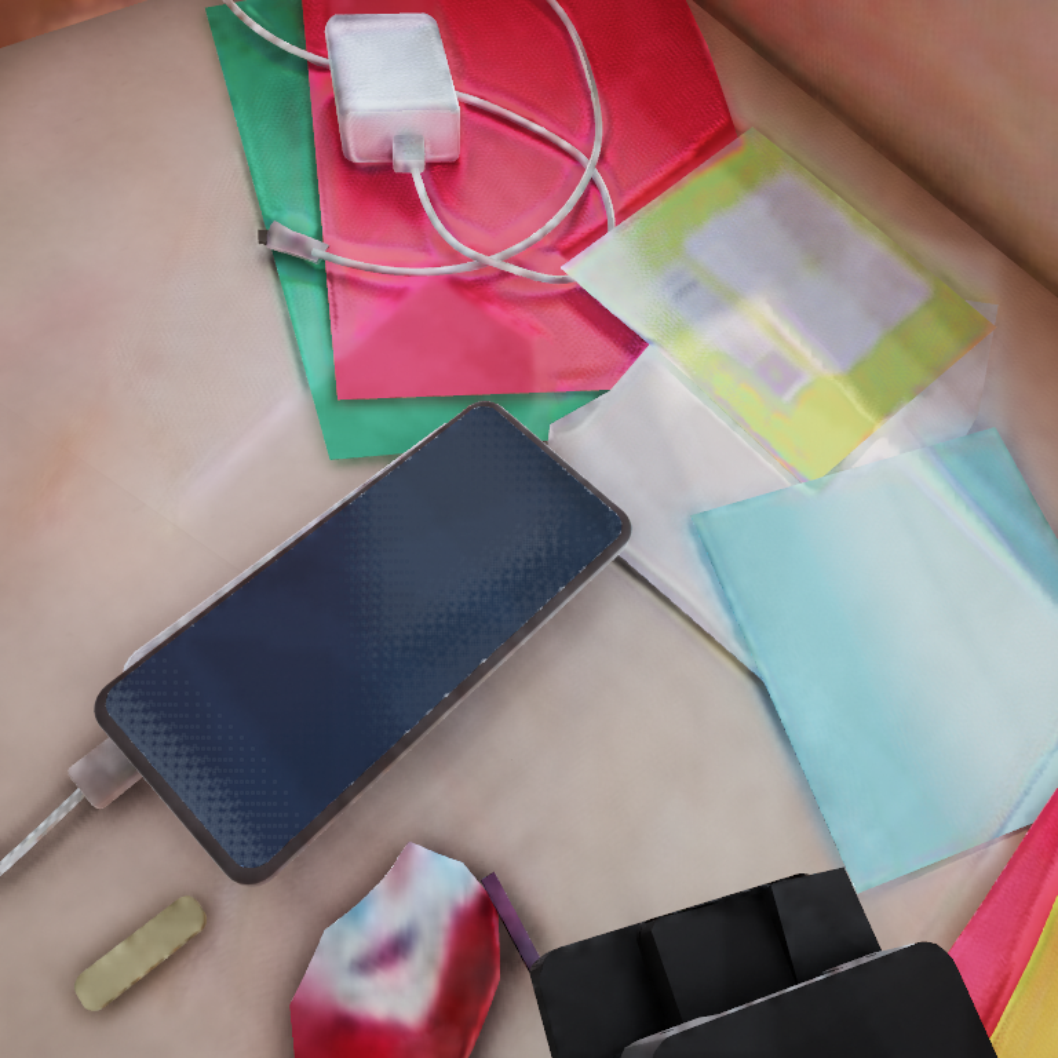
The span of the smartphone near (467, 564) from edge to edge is 7.8 centimeters.
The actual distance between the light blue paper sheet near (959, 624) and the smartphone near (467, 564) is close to 19.4 centimeters.
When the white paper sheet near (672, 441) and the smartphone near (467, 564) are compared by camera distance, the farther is the white paper sheet.
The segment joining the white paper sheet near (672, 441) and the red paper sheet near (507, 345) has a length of 8.3 centimeters.
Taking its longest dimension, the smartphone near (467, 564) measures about 16.8 centimeters.
